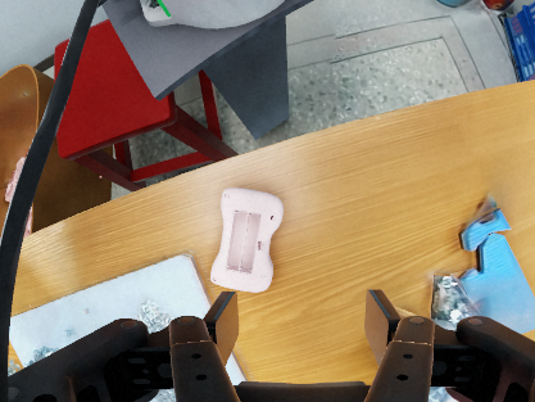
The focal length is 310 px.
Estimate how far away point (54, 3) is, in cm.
64.0
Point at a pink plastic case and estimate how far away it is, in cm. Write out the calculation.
Location: (250, 260)
Edge pixels: (238, 290), (254, 190)
Span in pixels = √((254 − 238)² + (290 − 190)²) = 101 px
Actual span ≈ 8.4 cm
Depth = focal length × actual span ÷ span in pixels = 310 × 8.4 ÷ 101 = 25.8 cm
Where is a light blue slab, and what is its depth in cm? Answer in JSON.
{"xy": [489, 280], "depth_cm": 25.4}
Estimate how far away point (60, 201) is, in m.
0.677
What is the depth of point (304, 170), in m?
0.267
